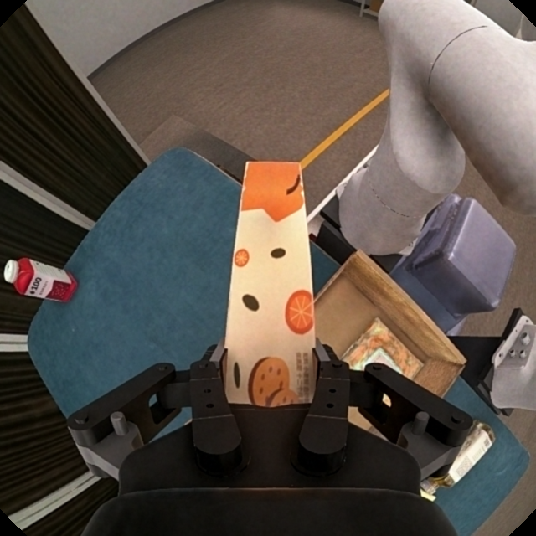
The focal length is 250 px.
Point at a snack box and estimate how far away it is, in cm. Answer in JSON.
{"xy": [266, 211], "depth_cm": 18.7}
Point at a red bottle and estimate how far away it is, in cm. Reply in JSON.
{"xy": [43, 274], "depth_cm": 35.4}
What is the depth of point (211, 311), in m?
0.43
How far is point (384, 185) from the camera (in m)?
0.27
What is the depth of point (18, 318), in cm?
54.7
